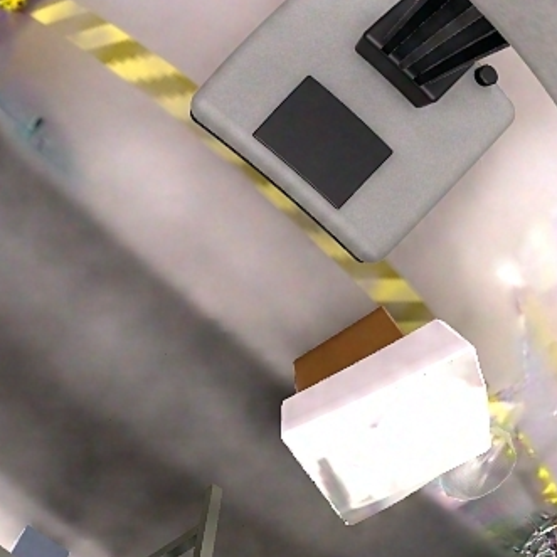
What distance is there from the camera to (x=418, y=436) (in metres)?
0.623

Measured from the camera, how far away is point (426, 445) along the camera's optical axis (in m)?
0.631

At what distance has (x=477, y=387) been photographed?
59.2 centimetres

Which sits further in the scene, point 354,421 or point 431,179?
point 431,179

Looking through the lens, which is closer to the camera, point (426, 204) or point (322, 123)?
point (322, 123)

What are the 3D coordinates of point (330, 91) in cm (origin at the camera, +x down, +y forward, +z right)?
(-32.8, 61.8, 9.2)

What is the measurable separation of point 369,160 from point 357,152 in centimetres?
2.5

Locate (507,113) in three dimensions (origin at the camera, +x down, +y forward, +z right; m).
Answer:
(-0.338, 0.620, 0.444)

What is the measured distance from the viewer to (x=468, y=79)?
0.605 metres

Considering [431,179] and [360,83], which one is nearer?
[360,83]

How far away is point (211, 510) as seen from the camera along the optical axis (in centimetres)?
97.7

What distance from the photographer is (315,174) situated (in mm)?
651

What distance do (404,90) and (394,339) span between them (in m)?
0.484

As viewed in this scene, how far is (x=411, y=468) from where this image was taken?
646 millimetres

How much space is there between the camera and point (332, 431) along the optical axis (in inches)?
24.33

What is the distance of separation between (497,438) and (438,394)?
59.5cm

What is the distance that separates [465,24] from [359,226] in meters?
0.411
